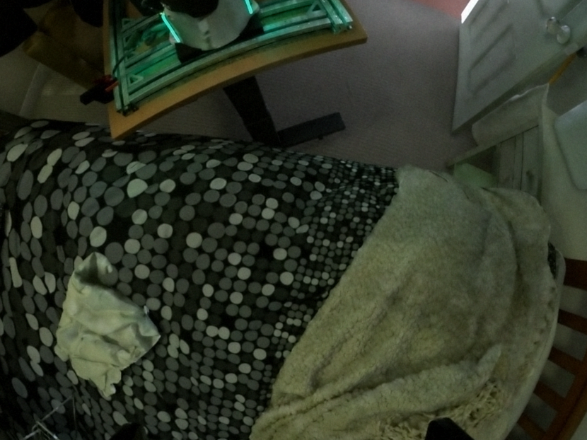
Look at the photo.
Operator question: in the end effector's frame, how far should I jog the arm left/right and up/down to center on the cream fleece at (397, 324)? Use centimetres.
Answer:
The gripper should go 19.0 cm right and 5.1 cm down.
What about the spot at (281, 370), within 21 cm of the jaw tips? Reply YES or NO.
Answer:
NO
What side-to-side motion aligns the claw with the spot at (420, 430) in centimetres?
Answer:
24.3 cm right.
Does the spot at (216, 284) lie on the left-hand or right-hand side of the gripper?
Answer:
The answer is left.
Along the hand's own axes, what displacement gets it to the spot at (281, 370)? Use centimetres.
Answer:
The TCP reaches the spot at (281, 370) after a tool-frame translation of 0.7 cm right, 14.1 cm down and 38.2 cm forward.
